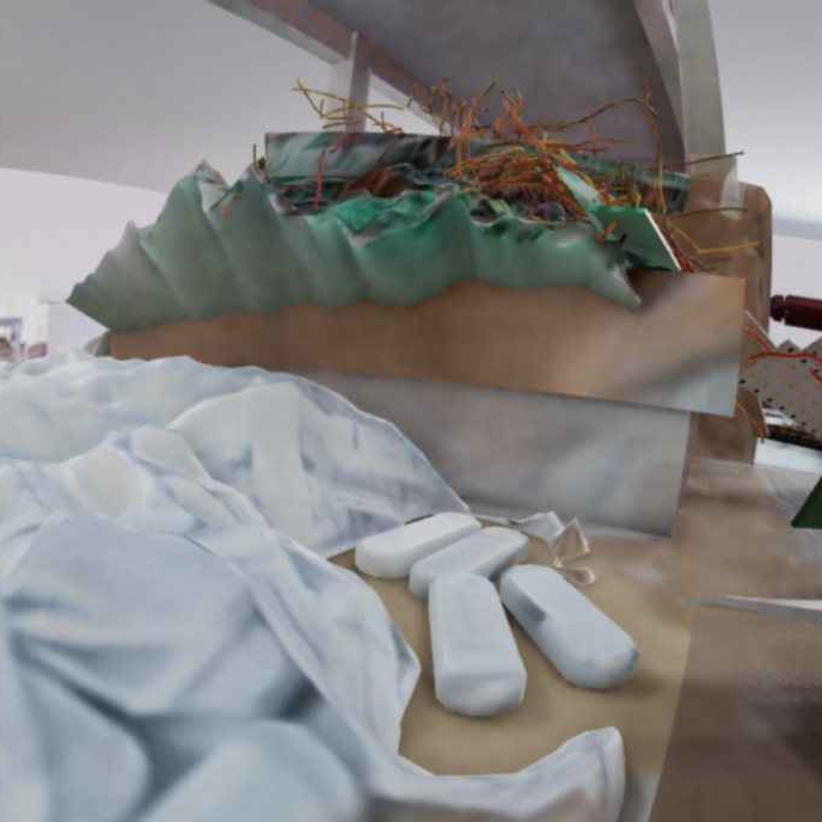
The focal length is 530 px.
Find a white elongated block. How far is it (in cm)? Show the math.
Location: (473, 636)
Opposite edges: (432, 647), (514, 641)
Span in pixels = sqrt((514 - 432)^2 + (647 - 641)^2) = 82 px
True span ≈ 1.9 cm
Distance from the camera = focal length * true span / span in pixels = 530 * 1.9 / 82 = 12.3 cm
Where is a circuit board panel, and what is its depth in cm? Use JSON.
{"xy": [820, 409], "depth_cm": 28.6}
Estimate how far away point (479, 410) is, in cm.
25.8
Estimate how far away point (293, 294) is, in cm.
30.0
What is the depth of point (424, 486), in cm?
23.9
